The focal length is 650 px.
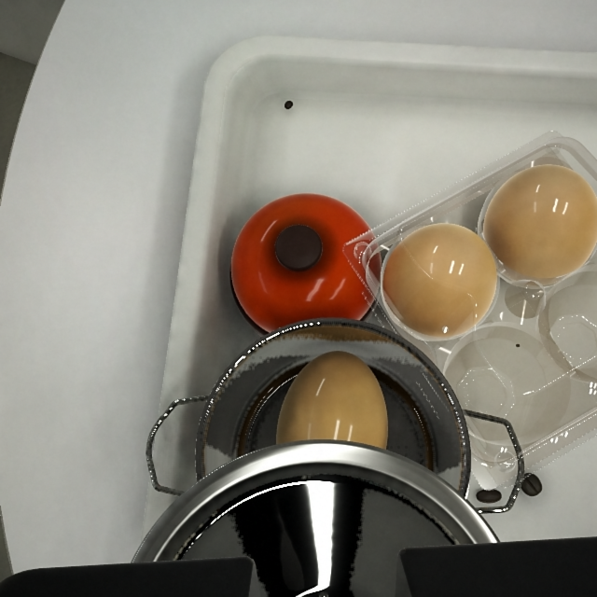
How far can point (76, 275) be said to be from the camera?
1.067 feet

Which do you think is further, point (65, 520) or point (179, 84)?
point (179, 84)

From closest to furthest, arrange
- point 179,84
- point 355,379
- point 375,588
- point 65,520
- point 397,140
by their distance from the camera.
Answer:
1. point 375,588
2. point 355,379
3. point 65,520
4. point 397,140
5. point 179,84

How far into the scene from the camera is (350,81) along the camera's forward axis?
32.1 centimetres

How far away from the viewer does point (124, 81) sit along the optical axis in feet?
1.155

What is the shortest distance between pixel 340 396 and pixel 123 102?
0.671 feet

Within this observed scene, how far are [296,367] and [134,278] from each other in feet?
0.306

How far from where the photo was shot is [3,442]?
0.306 meters

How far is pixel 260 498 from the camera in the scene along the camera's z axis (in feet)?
0.521

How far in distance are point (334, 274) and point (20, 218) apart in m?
0.173

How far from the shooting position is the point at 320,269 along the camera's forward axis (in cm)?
27.0

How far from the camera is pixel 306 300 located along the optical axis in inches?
10.60

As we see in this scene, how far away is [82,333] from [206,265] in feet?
0.250

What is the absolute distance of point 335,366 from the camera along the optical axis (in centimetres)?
25.8

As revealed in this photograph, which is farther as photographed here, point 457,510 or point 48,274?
point 48,274

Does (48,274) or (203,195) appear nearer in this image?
(203,195)

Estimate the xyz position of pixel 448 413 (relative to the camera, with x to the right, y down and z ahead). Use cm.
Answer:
(5.4, 4.2, 23.7)

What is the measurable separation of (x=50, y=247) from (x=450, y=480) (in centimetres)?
22.2

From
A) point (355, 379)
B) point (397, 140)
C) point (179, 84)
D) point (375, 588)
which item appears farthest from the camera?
point (179, 84)

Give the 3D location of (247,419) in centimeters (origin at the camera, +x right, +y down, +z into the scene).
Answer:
(-2.3, 5.4, 29.4)

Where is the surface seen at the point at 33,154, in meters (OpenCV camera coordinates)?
(-0.140, -0.076, 0.345)

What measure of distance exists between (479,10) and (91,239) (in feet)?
0.774

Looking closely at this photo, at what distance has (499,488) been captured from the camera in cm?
28.1
